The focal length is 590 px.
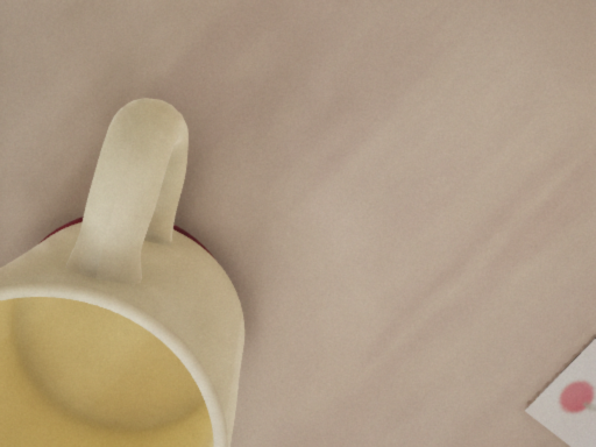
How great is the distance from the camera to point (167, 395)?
0.783 ft

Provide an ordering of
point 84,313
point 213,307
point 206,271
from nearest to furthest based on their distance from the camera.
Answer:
point 213,307 → point 206,271 → point 84,313

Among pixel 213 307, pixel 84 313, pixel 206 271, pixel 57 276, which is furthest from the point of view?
pixel 84 313

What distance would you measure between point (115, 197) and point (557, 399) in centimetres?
20.4

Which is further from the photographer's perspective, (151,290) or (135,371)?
(135,371)

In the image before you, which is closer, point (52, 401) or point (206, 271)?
point (206, 271)

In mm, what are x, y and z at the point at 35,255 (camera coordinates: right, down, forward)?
(-78, 10, 175)

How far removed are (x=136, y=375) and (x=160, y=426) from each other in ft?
0.076

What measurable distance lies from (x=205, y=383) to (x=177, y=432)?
89 millimetres

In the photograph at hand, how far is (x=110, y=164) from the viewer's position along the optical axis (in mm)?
153

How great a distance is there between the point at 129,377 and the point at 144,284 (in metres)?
0.089

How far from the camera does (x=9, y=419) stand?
21.2 cm

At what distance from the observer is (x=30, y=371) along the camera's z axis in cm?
23.4

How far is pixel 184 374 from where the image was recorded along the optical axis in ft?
0.777

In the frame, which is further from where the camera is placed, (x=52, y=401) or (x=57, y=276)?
(x=52, y=401)

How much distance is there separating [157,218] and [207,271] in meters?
0.026

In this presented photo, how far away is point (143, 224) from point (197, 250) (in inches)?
2.54

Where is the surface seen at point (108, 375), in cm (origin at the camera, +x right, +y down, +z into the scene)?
(-7.6, 6.1, 23.6)

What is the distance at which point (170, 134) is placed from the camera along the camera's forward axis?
0.533 feet

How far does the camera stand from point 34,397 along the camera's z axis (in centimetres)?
23.0

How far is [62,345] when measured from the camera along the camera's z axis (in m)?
0.233

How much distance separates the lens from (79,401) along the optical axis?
0.238 m

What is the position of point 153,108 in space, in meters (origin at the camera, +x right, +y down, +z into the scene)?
(-0.040, -0.032, 0.163)
